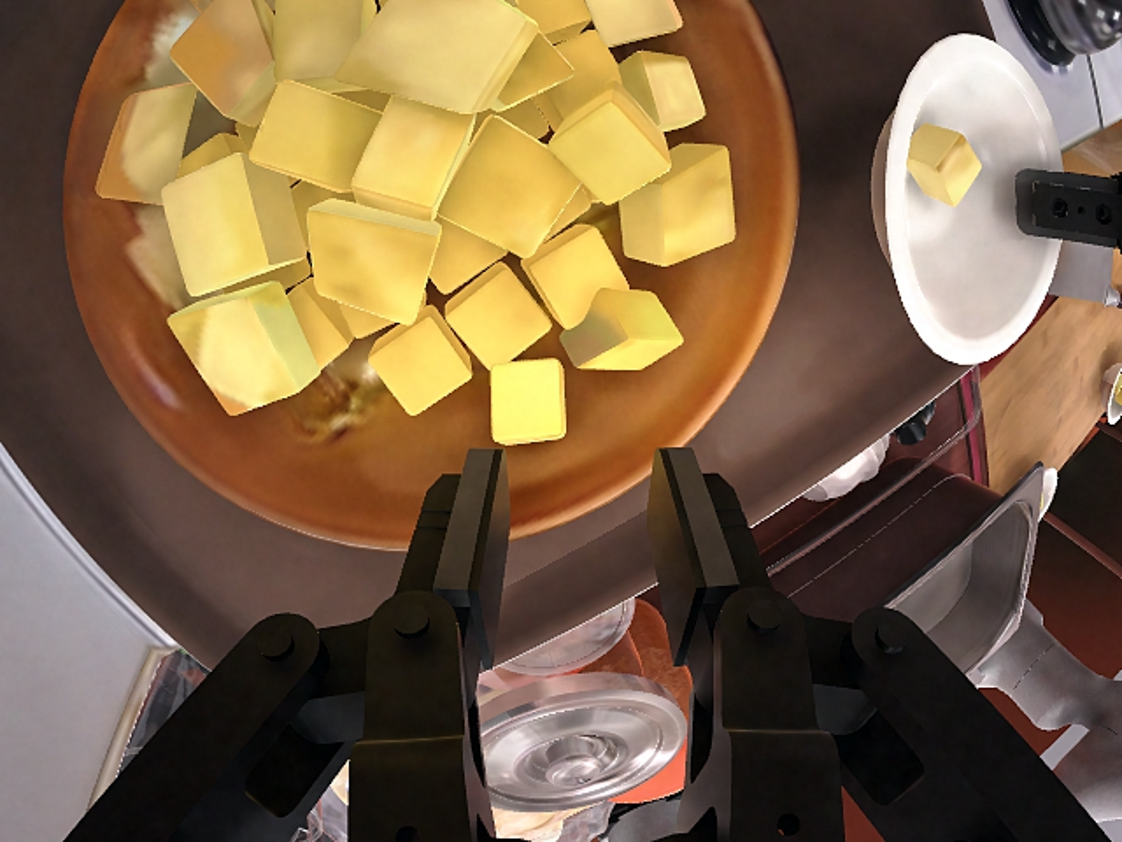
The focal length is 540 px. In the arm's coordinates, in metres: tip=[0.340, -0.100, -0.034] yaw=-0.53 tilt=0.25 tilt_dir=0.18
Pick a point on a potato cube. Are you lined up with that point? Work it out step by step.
Potato cube: at (516, 395)
Going straight down, the gripper lands at: (551, 434)
Offset right in the image ≈ -0.008 m
Offset up in the image ≈ 0.009 m
Image right, in the arm's axes = (cos(yaw), sin(yaw)) = (cos(-0.53), sin(-0.53)) = (0.863, -0.506)
Image up, in the arm's axes = (-sin(yaw), cos(yaw)) = (0.506, 0.863)
Move = offset right × image right + offset up × image up = -0.008 × (0.863, -0.506) + 0.009 × (0.506, 0.863) = (-0.002, 0.012) m
New position = tip + move = (0.340, -0.100) + (-0.002, 0.012) = (0.338, -0.088) m
Length of the move = √((-0.002)² + 0.012²) = 0.012 m
Lined up (within 0.02 m)? 0.012 < 0.02, so yes
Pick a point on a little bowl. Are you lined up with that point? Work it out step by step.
Little bowl: at (942, 255)
Going straight down, the gripper lands at: (551, 434)
Offset right in the image ≈ 0.132 m
Offset up in the image ≈ 0.050 m
Image right, in the arm's axes = (cos(yaw), sin(yaw)) = (cos(-0.53), sin(-0.53)) = (0.863, -0.506)
Image up, in the arm's axes = (-sin(yaw), cos(yaw)) = (0.506, 0.863)
Move = offset right × image right + offset up × image up = 0.132 × (0.863, -0.506) + 0.050 × (0.506, 0.863) = (0.139, -0.024) m
New position = tip + move = (0.340, -0.100) + (0.139, -0.024) = (0.479, -0.124) m
Length of the move = √(0.139² + (-0.024)²) = 0.141 m
Lined up (within 0.02 m)? 0.141 ≥ 0.02, so no
